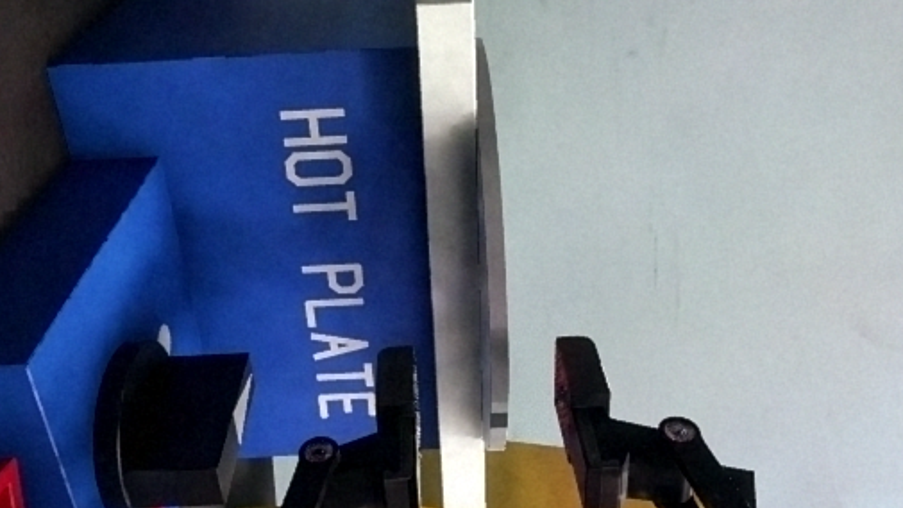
Only counting the approach direction, the wafer @ column 485, row 177 is forward of the fingertip plane by 1.9 centimetres.
In the pointing direction, the distance still to close between the jaws and the surface at column 408, row 88 is 4.6 centimetres.
To reach the surface at column 346, row 156, the hand has to go left.
To center on the surface at column 408, row 88, the arm must translate left.
The forward offset of the surface at column 346, row 156 from the gripper's fingertips along the approach axis is 4.6 centimetres.
Viewed through the wrist-mounted camera, the wafer @ column 485, row 177 is displaced vertically from the gripper's boresight by 3.9 centimetres up.
